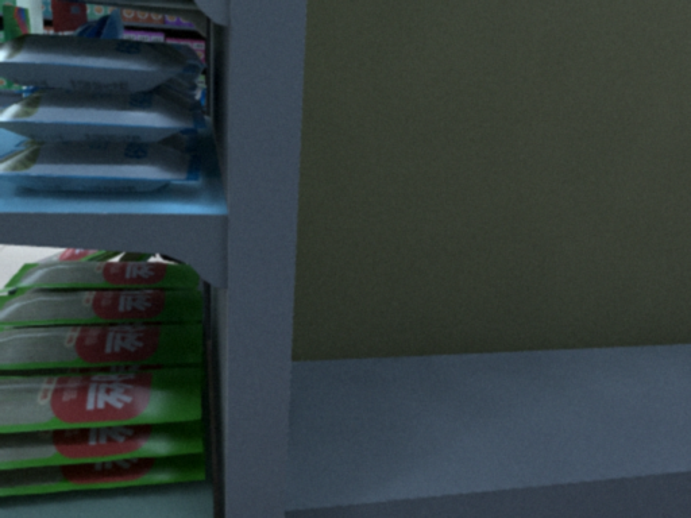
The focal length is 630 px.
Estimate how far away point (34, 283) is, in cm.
110.8
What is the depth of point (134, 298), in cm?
102.7
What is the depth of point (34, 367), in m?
0.84
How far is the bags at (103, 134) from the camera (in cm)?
59.3
